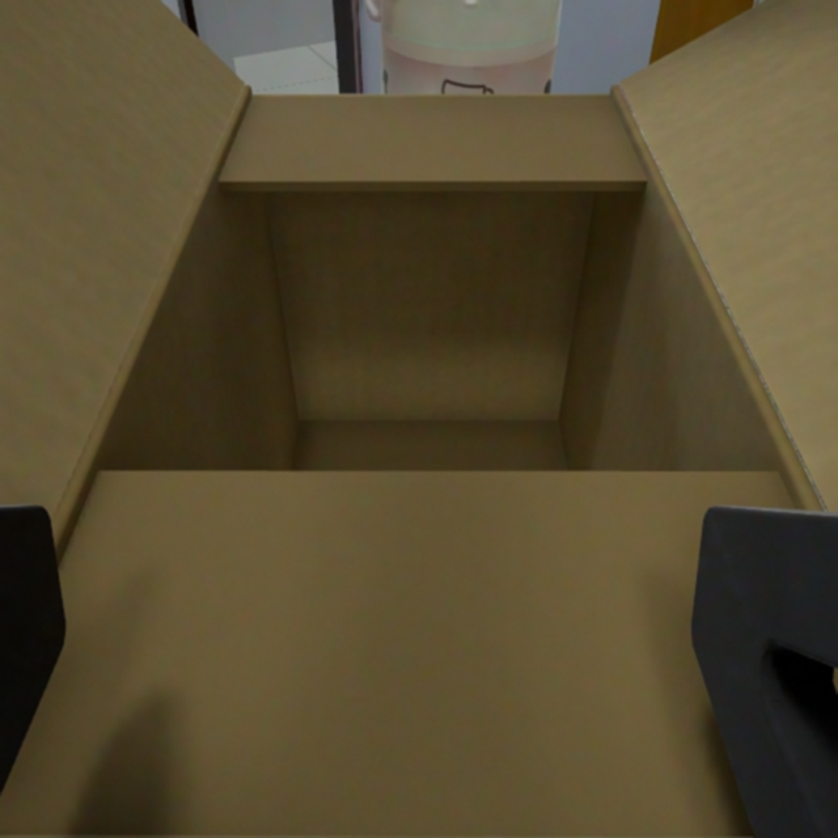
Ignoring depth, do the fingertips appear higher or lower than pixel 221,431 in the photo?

lower

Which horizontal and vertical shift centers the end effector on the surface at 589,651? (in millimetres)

24 to the right; 18 down

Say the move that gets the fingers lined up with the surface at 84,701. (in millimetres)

34 to the left; 20 down

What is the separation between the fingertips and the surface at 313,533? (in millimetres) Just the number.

33

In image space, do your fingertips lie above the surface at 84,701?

yes

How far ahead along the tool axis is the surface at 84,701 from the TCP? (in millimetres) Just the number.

8

